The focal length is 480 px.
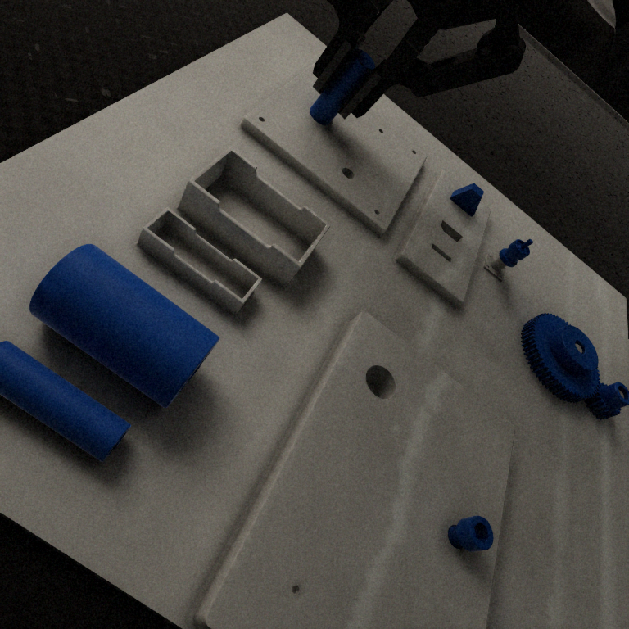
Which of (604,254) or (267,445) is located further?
(604,254)

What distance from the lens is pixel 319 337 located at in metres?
0.239

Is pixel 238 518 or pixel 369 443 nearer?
pixel 238 518

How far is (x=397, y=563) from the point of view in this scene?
0.185 m

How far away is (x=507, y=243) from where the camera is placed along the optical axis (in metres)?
0.375

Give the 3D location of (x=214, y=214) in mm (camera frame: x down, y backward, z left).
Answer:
(-48, -228, 48)

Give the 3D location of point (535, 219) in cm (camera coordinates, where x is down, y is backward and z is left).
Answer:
(-8.6, -43.5, -20.2)

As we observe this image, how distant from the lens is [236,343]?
8.42 inches

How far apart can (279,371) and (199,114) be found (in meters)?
0.162

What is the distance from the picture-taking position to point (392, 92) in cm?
42.2

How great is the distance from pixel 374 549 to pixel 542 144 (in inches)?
20.01

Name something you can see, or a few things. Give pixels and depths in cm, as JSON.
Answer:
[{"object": "blue stepped cylinder", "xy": [515, 247], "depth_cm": 32.5}, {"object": "larger blue gear", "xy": [556, 357], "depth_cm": 31.0}, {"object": "thin blue cylinder", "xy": [55, 400], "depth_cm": 15.4}, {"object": "small blue block", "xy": [475, 193], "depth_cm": 33.9}, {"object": "thick blue cylinder", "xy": [141, 317], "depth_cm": 16.3}, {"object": "small blue gear", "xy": [603, 407], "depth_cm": 31.3}]

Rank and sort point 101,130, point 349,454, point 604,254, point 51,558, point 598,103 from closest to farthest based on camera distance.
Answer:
point 51,558, point 349,454, point 101,130, point 604,254, point 598,103

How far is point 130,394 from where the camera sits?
0.181 meters

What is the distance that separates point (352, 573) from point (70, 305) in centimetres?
13.8

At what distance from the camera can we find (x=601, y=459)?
0.982ft

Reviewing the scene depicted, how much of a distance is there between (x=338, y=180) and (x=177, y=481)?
7.89 inches

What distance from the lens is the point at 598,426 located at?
12.39 inches
